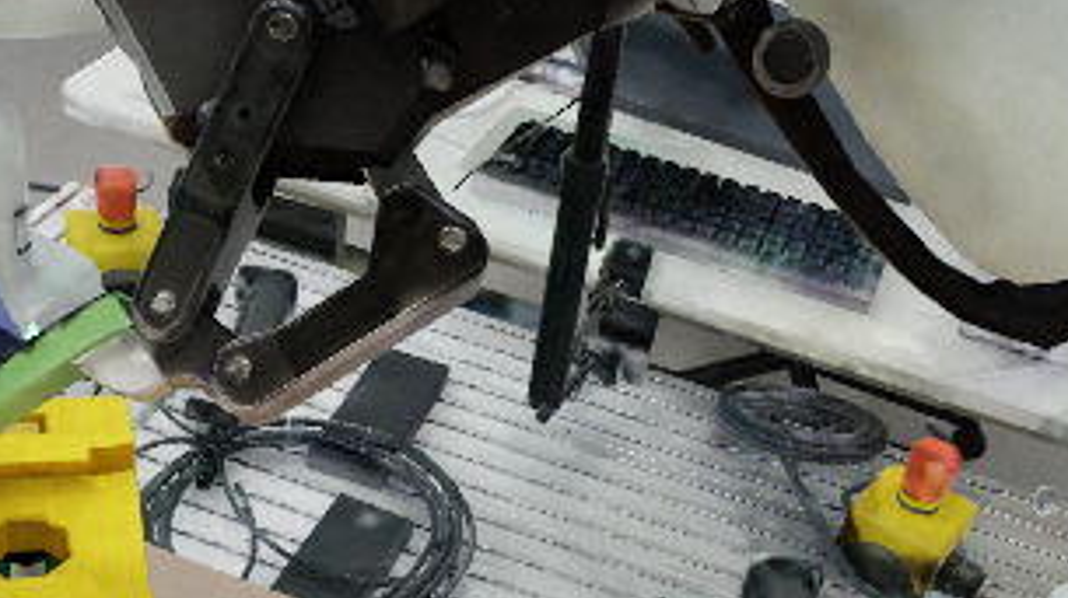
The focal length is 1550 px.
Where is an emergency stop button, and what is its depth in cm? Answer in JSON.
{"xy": [915, 505], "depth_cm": 110.7}
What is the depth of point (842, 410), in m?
1.25
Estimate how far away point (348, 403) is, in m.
1.20
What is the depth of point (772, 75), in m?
0.37
